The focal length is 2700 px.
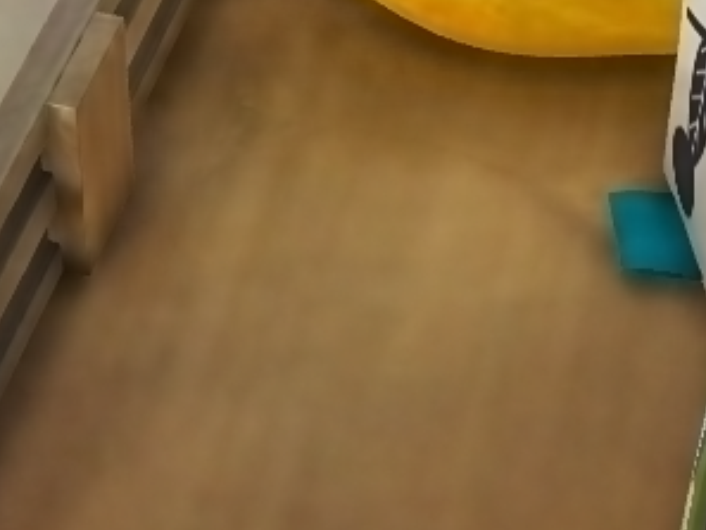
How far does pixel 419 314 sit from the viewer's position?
1.854 ft

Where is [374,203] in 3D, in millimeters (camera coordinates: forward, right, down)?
(588, 5, -13)

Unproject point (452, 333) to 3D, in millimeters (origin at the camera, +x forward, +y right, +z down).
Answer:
(562, 21, 14)

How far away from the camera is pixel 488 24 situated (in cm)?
60.2

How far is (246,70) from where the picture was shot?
0.62 metres

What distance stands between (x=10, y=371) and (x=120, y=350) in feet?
0.07

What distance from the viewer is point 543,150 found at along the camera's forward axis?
60.0 cm

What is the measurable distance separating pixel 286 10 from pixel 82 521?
6.19 inches

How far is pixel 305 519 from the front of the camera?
1.729 ft

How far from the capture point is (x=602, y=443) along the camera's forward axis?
0.54 m

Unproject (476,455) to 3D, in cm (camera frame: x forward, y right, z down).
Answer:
(53.9, 2.5, 3.8)

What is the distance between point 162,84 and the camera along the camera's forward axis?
614 mm

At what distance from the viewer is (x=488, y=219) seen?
58.5 cm

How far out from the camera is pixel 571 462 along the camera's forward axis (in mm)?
538
